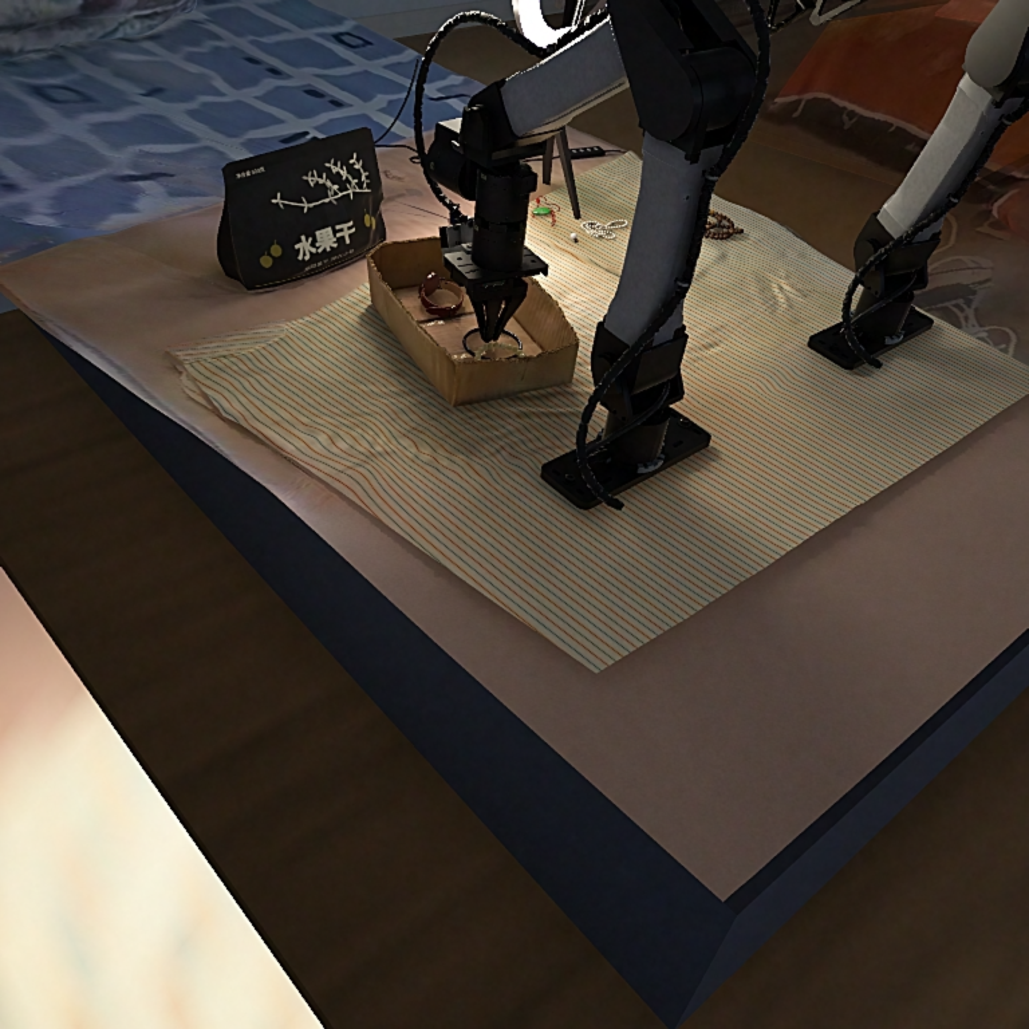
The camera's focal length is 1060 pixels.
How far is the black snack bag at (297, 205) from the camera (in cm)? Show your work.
Actual span ≈ 15.0 cm
Opposite edges: (282, 148), (315, 274)
Span in pixels = √((315 - 282)² + (274 - 148)²) = 130 px
Depth = focal length × actual span / span in pixels = 1060 × 15.0 / 130 = 122.3 cm
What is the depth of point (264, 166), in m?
1.226
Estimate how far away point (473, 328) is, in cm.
125.7
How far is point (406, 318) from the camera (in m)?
1.159
